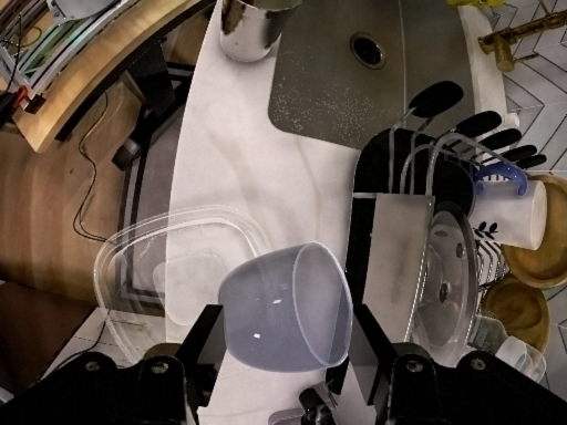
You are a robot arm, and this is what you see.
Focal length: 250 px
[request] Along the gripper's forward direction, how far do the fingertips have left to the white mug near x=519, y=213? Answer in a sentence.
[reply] The forward offset of the white mug near x=519, y=213 from the gripper's fingertips along the gripper's pointing direction is 9.6 cm.
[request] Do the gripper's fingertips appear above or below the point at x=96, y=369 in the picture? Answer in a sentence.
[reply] The gripper's fingertips appear above the point at x=96, y=369 in the picture.
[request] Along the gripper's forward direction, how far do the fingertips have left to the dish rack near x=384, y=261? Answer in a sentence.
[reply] The forward offset of the dish rack near x=384, y=261 from the gripper's fingertips along the gripper's pointing direction is 9.4 cm.
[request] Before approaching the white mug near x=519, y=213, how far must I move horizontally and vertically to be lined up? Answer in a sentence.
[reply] In the plane perpendicular to the gripper's axis, the tool must move to align with the white mug near x=519, y=213 by 25.9 cm right and 3.4 cm up.
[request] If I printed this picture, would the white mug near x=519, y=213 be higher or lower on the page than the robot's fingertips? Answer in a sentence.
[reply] The white mug near x=519, y=213 is higher in the picture.
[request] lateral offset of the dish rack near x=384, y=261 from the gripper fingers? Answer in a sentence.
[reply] In the left-right direction, the dish rack near x=384, y=261 is displaced from the claw by 8.2 cm right.
